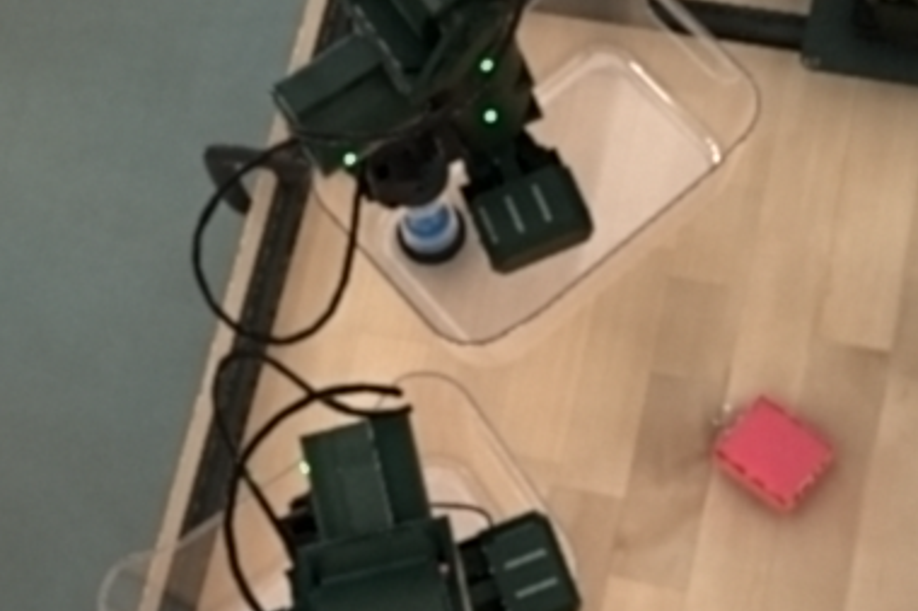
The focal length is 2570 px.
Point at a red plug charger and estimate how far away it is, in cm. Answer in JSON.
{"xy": [786, 469], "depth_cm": 154.9}
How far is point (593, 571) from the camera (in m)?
1.57
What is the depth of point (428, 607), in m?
1.17
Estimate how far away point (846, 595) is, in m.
1.54
